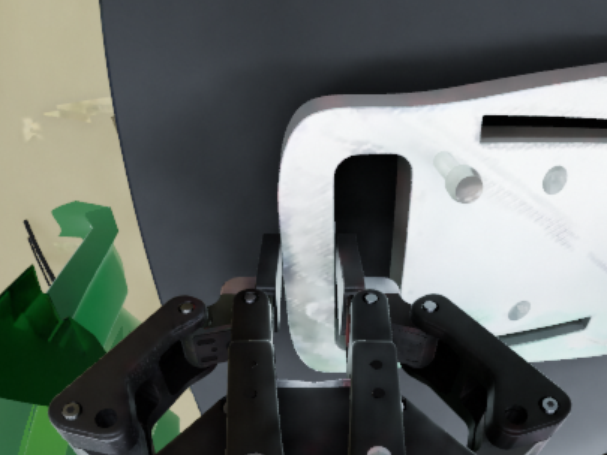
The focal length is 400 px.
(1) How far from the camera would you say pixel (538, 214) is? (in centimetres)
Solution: 14.8
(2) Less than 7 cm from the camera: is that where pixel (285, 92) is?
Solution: no
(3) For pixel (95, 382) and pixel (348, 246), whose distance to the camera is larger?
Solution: pixel (348, 246)
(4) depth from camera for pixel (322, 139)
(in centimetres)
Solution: 13.1
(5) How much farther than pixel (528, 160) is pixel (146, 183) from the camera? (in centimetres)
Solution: 3.6
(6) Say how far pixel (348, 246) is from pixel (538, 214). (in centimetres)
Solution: 8.2
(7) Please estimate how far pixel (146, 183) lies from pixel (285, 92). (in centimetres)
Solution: 7.5
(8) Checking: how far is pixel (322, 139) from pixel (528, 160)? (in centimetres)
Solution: 8.0
